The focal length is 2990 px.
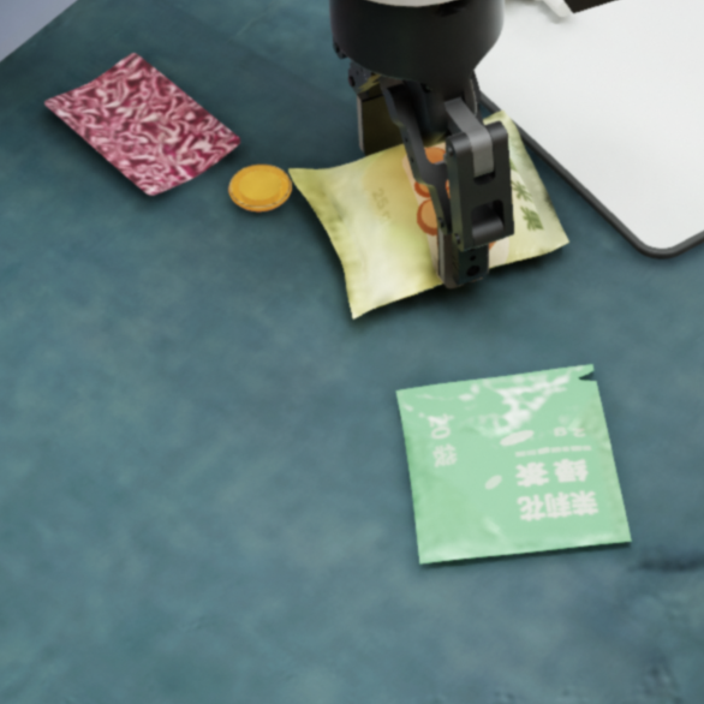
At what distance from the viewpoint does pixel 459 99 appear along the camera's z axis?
1.280 meters

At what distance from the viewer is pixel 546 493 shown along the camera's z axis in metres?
1.268

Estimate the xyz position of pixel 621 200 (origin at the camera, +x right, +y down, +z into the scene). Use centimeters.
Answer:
(12.5, -7.0, 138.5)

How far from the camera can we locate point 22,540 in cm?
126.9

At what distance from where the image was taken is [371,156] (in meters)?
1.388

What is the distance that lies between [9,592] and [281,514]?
0.120 metres

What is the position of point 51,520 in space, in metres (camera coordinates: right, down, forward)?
(-0.128, 0.072, 1.275)

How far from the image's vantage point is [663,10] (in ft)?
4.832

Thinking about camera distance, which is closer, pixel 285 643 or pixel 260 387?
pixel 285 643

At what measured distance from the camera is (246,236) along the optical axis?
1.385 metres

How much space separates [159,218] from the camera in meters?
1.395

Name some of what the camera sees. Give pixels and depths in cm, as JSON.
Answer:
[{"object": "pink packet", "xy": [167, 150], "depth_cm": 142.4}, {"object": "green packet", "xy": [526, 482], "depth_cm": 127.2}]

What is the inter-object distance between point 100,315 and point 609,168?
24.8cm

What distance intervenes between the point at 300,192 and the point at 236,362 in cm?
11.0

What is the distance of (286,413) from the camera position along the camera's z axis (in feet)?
4.301

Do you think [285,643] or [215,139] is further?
[215,139]

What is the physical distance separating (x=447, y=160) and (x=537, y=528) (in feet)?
0.525

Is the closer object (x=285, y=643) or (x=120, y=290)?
(x=285, y=643)
